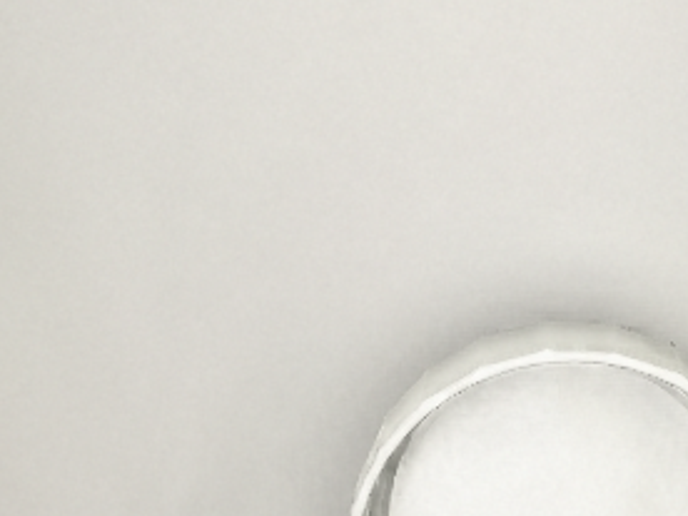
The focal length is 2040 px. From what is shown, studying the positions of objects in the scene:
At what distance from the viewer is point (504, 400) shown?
7.41 inches

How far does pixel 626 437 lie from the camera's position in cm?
18.8

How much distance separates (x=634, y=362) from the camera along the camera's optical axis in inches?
6.90

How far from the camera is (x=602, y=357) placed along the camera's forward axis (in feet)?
0.575

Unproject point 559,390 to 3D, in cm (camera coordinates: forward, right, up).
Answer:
(18.8, 2.0, -1.2)

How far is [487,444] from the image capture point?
190 millimetres

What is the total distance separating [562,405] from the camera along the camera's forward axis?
188 mm

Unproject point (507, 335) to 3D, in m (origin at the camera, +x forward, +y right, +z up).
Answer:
(0.184, 0.015, -0.007)

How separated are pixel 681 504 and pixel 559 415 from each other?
1.5 cm

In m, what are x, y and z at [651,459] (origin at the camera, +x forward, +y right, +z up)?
(0.189, 0.029, -0.019)

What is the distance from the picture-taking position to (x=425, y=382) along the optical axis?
7.23 inches

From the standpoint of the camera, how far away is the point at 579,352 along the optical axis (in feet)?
0.576

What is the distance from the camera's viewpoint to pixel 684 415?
187 mm
